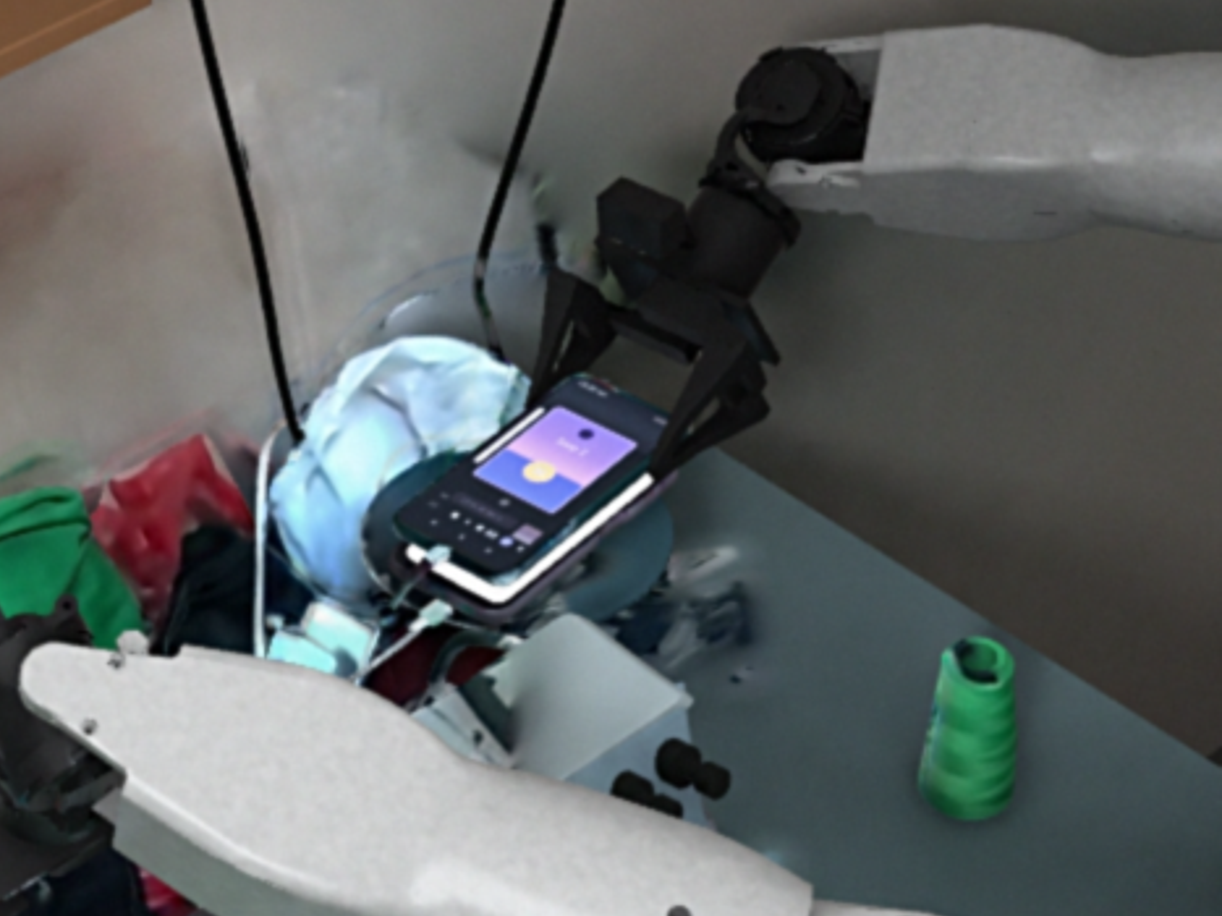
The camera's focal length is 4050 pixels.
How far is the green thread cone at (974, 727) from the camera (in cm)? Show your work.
Physical size ~ 4.6 cm
Edges: (929, 725), (1017, 730)
Size in the image = sqrt((1017 - 929)**2 + (730 - 725)**2) = 88 px
Distance from the camera = focal length * physical size / size in the image = 4050 * 4.6 / 88 = 211.7 cm
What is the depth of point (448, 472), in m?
2.154
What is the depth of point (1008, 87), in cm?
217.1
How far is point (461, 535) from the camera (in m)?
2.112
